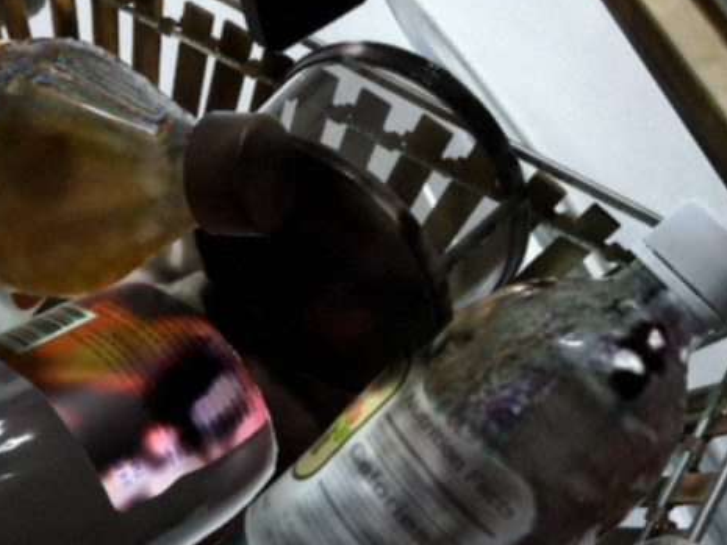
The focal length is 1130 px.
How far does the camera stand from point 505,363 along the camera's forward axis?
0.891 ft

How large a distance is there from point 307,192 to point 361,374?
0.190 ft

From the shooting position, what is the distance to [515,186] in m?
0.311

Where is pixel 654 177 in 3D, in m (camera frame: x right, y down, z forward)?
(0.123, -0.040, 0.485)

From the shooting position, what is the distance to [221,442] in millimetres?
305

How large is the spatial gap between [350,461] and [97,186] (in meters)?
0.093

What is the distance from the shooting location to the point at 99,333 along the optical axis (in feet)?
1.015

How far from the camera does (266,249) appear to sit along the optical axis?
31.2 centimetres

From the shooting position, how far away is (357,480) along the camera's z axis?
0.918ft

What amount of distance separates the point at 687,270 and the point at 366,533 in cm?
10.1

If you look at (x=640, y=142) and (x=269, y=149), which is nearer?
(x=269, y=149)

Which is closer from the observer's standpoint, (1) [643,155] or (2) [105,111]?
(2) [105,111]

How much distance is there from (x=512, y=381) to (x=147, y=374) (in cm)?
9.9

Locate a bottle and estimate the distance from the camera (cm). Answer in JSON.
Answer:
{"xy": [468, 481], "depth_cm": 26.8}

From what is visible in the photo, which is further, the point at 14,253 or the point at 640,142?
the point at 640,142

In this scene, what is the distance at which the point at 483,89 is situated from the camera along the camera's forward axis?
1.528ft

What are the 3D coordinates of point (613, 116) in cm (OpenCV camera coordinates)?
(10.9, -6.8, 49.8)

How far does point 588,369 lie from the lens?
0.878 ft
